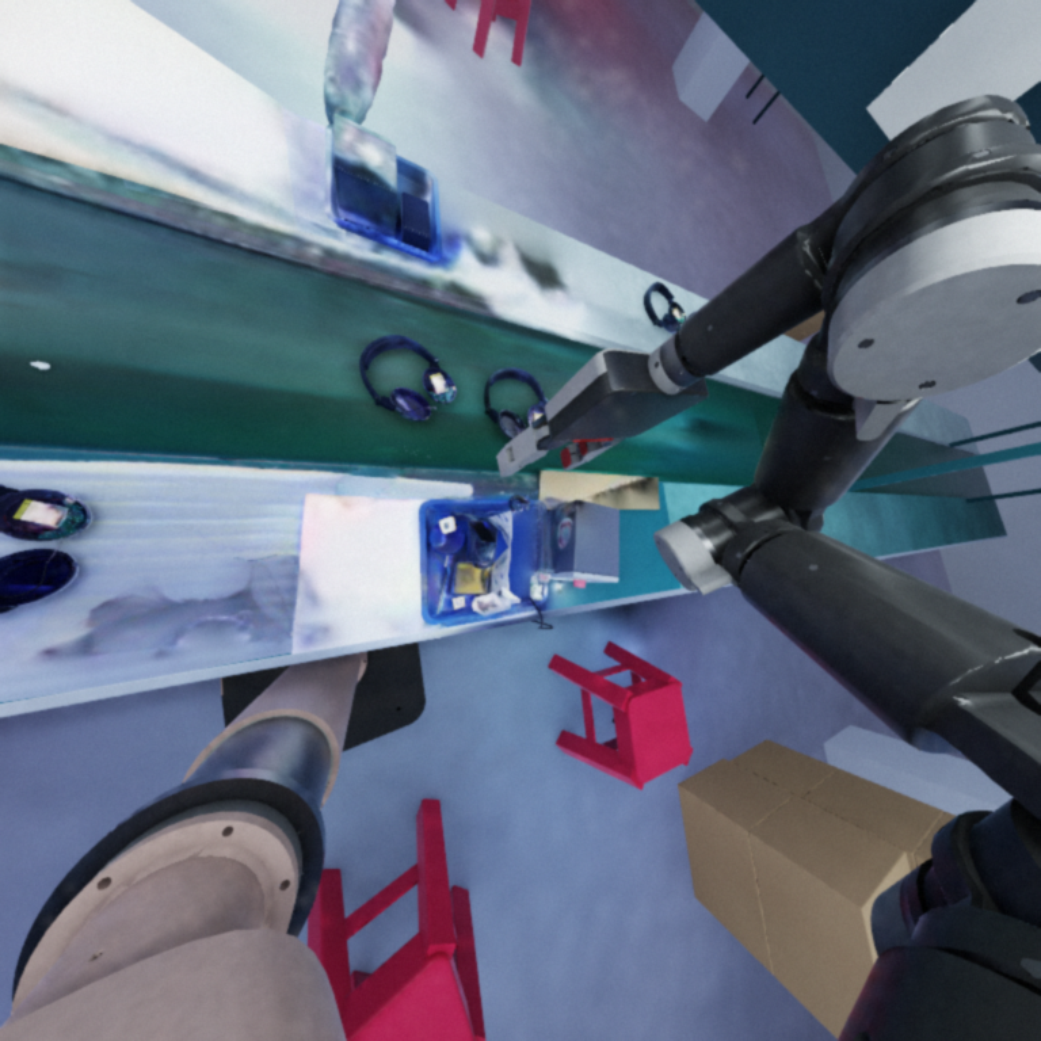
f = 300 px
the dark box located at (353, 148) to the dark blue headphones located at (41, 518) dist: 79.5 centimeters.
sensor-to-blue plastic tray located at (527, 536) distance: 69.6 centimeters.
the dark box located at (353, 148) est. width: 11.7 centimeters.
the dark box located at (353, 148) camera depth: 58.6 centimeters.
nearer to lens (the dark blue headphones located at (41, 518) / the red stool located at (656, 706)): The dark blue headphones.
